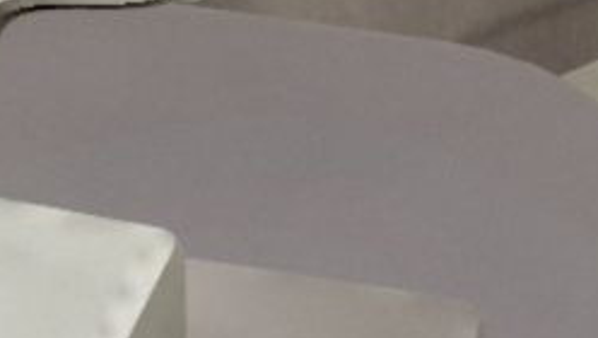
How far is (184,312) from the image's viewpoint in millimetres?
415

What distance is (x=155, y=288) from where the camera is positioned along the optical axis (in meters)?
0.400

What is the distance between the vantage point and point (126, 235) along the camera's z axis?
0.407 meters

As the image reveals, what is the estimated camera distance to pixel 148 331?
397mm

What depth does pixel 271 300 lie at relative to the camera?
0.437 metres

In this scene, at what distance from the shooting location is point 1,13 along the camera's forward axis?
18.37 inches

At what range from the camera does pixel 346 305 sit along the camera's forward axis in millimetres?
437

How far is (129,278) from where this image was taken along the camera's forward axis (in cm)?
39.9
